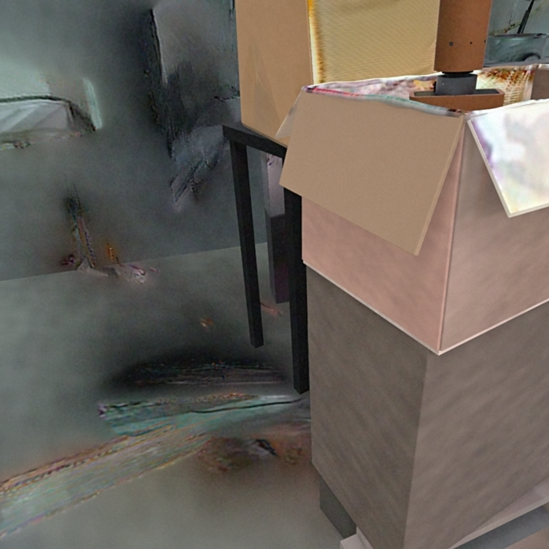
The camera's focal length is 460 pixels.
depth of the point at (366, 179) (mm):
452
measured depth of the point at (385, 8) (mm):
696
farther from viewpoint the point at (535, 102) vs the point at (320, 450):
point at (320, 450)
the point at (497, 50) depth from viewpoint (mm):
1085
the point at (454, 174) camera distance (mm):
384
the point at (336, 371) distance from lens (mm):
685
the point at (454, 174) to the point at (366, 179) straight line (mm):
91
